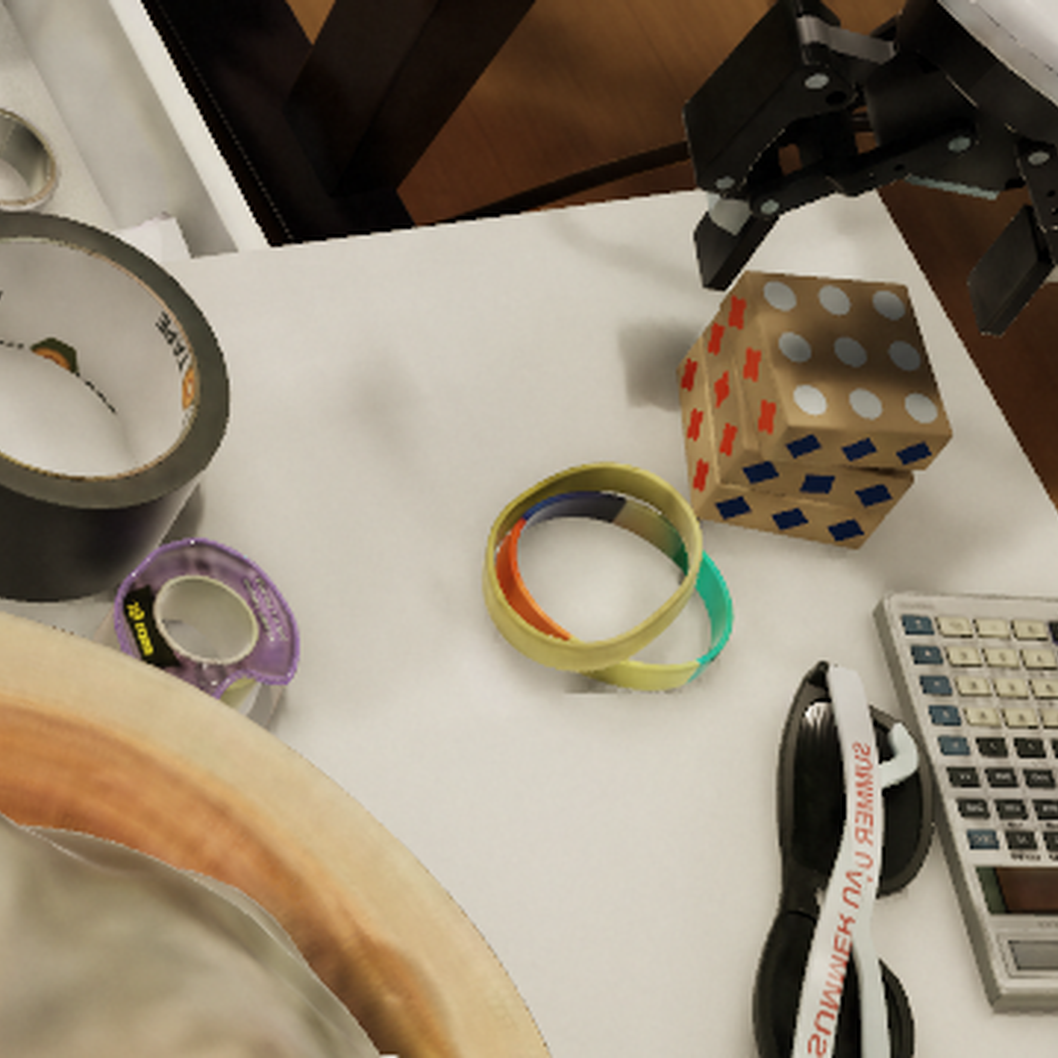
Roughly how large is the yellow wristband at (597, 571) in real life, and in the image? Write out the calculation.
Physical size: about 5.9 cm
Opposite edges: (520, 493), (660, 634)
Size in the image = sqrt((660 - 520)^2 + (634 - 493)^2) = 199 px
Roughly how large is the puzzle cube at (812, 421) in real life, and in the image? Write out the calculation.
Physical size: about 7.8 cm
Opposite edges: (802, 538), (825, 276)
Size in the image = sqrt((825 - 802)^2 + (538 - 276)^2) = 263 px
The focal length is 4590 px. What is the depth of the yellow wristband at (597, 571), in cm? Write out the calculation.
Depth = focal length * physical size / size in the image = 4590 * 5.9 / 199 = 136.1 cm
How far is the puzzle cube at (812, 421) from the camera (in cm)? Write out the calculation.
Depth = focal length * physical size / size in the image = 4590 * 7.8 / 263 = 136.1 cm
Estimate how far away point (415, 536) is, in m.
1.31
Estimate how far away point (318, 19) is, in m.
2.50
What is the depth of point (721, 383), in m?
1.35
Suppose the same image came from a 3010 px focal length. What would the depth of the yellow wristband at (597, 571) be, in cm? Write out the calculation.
Depth = focal length * physical size / size in the image = 3010 * 5.9 / 199 = 89.2 cm
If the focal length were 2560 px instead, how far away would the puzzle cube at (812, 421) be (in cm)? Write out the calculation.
Depth = focal length * physical size / size in the image = 2560 * 7.8 / 263 = 75.9 cm
